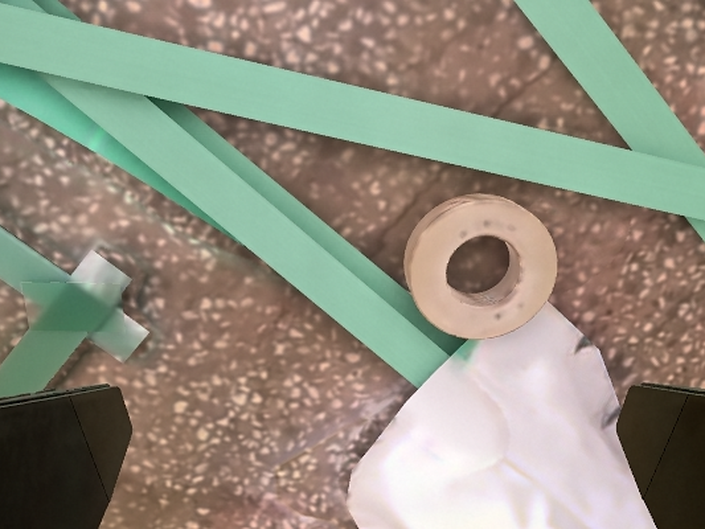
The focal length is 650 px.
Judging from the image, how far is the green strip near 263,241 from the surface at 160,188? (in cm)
3.5 cm

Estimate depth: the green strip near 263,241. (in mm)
198 mm

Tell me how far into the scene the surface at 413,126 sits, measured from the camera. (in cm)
18.7 cm

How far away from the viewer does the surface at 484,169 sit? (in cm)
19.2 cm

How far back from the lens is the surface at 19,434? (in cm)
8.0 cm

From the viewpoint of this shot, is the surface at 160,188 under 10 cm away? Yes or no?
no

